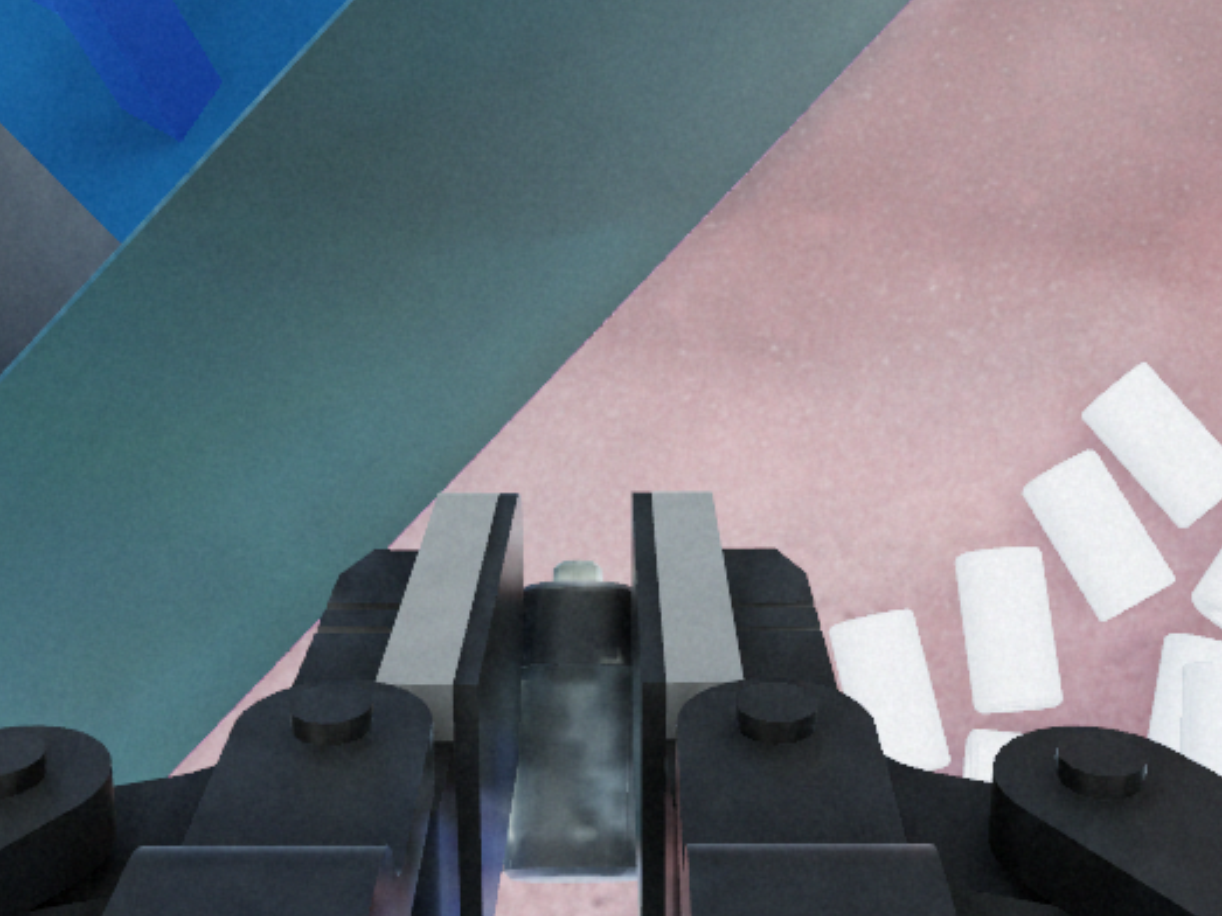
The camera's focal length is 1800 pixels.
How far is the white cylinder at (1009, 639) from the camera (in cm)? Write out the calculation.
Real size ≈ 2.5 cm
Edge pixels: (998, 549), (1019, 709)
Size in pixels = √((1019 − 998)² + (709 − 549)²) = 161 px
Depth = focal length × real size / size in pixels = 1800 × 2.5 / 161 = 28.0 cm
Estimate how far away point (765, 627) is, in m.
0.133
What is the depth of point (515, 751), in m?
0.146
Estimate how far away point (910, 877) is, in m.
0.084
